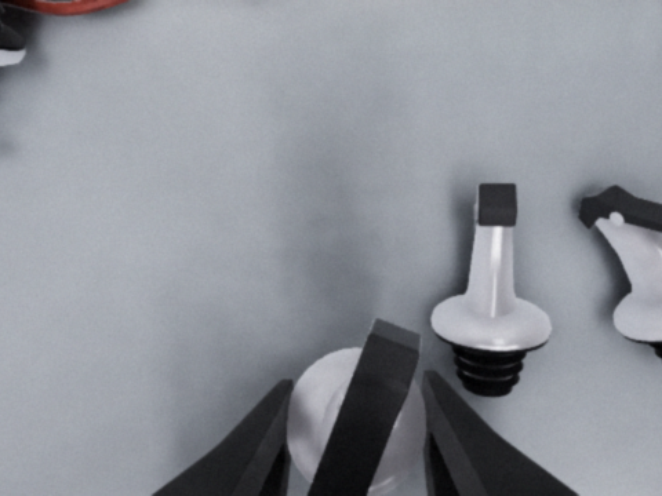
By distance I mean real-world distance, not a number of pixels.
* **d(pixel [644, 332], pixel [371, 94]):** 11 cm.
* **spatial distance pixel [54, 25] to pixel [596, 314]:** 19 cm.
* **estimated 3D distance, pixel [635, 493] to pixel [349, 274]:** 13 cm.
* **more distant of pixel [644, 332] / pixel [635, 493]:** Pixel [635, 493].
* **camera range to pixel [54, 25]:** 14 cm.
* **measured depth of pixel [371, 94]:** 14 cm.
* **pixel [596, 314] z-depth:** 14 cm.
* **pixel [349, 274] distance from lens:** 14 cm.
